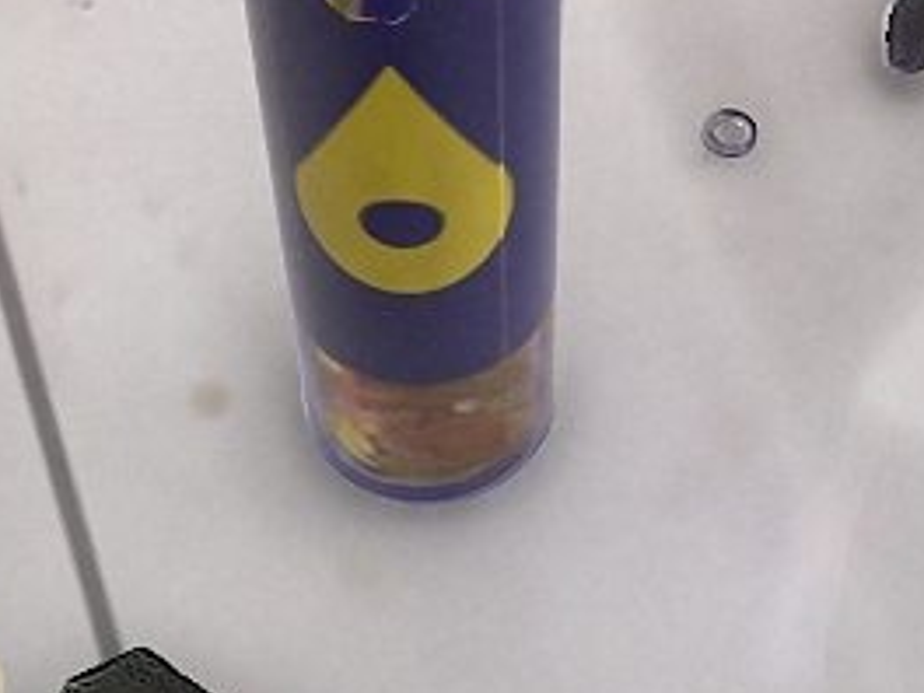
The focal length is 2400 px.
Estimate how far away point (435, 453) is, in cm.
44.5
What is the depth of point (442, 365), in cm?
41.9
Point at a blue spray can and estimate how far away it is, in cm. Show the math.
Position in the image: (397, 134)
Edges: (252, 49), (560, 49)
Span in the image = 560 - 252 = 308 px
Real span ≈ 4.7 cm
Distance from the camera = focal length · real span / span in the image = 2400 · 4.7 / 308 = 36.6 cm
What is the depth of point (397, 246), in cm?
38.7
